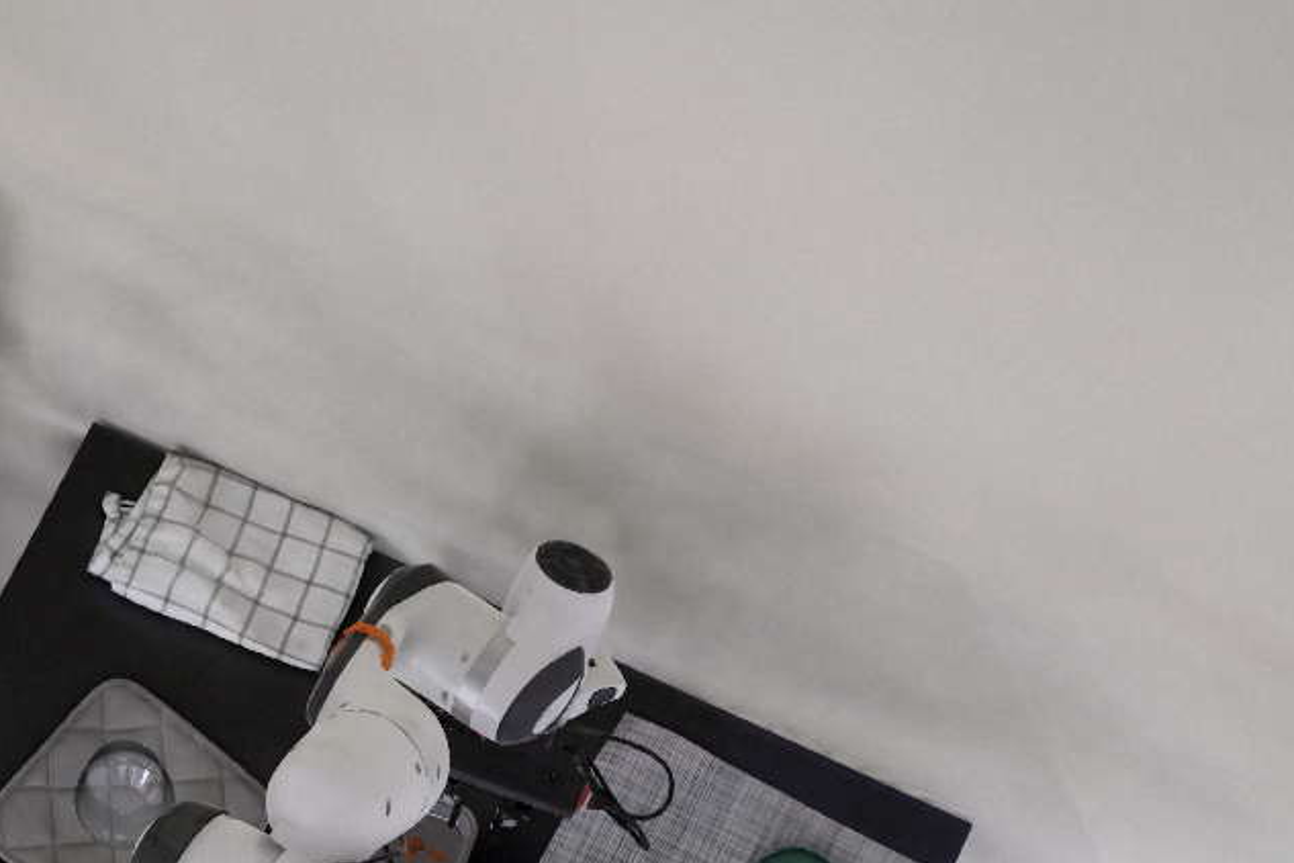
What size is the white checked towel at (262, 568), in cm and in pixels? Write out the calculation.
Physical size ≈ 25.2 cm
Endpoints: (102, 502), (349, 604)
Apparent size = √((349 − 102)² + (604 − 502)²) = 267 px
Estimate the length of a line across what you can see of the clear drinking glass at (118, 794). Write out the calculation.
Physical size ≈ 9.4 cm
Endpoints: (85, 831), (156, 754)
Apparent size = √((156 − 85)² + (831 − 754)²) = 105 px
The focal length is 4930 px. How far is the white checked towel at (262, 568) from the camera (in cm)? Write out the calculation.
Depth = focal length × physical size ÷ apparent size = 4930 × 25.2 ÷ 267 = 465.3 cm
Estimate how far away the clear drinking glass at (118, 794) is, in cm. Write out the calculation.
Depth = focal length × physical size ÷ apparent size = 4930 × 9.4 ÷ 105 = 441.4 cm
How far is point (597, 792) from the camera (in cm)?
434.1
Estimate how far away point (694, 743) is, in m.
4.554
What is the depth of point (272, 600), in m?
4.576
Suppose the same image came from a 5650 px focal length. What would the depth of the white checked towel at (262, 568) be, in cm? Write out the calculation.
Depth = focal length × physical size ÷ apparent size = 5650 × 25.2 ÷ 267 = 533.3 cm
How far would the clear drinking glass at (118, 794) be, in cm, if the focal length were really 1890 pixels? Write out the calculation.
Depth = focal length × physical size ÷ apparent size = 1890 × 9.4 ÷ 105 = 169.2 cm
